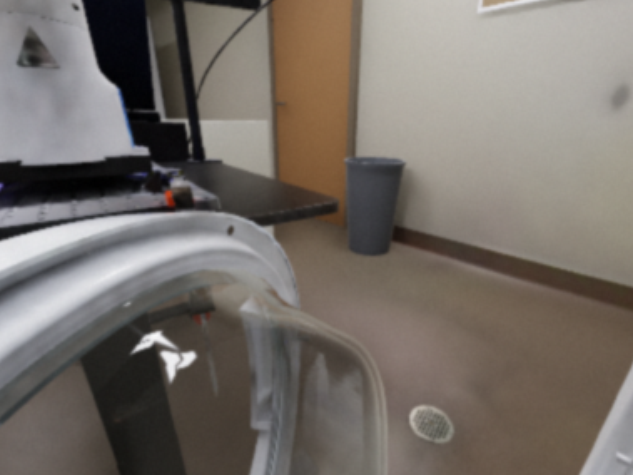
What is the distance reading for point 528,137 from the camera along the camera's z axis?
1638 millimetres

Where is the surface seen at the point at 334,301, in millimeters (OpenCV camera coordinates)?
(99, 335, 1579)

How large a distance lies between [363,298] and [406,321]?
267 millimetres

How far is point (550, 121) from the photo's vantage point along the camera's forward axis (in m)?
1.56

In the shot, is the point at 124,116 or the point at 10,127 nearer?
the point at 10,127

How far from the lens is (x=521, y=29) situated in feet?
5.13

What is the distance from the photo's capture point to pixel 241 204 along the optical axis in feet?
1.33

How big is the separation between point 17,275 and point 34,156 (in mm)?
328

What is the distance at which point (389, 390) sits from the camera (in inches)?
41.14

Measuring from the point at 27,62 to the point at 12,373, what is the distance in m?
0.37

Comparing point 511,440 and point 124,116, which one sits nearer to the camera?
point 124,116

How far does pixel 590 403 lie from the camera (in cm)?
98.7

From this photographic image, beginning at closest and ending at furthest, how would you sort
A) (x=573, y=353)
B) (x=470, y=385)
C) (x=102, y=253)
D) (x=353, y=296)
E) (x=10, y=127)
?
(x=102, y=253), (x=10, y=127), (x=470, y=385), (x=573, y=353), (x=353, y=296)

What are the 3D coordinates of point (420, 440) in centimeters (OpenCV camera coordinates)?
(30.1, 58.7, 87.4)

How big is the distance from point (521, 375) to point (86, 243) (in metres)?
1.39

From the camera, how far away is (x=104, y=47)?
0.70m

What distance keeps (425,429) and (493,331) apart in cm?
64.9

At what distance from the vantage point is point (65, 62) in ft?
1.13

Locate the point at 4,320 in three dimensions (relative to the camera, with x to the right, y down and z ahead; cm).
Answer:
(-9.0, 2.4, 9.2)

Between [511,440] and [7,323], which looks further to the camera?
[511,440]

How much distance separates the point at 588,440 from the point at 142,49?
5.146ft

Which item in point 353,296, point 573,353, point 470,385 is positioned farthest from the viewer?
point 353,296

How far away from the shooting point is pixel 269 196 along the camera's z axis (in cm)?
45.1
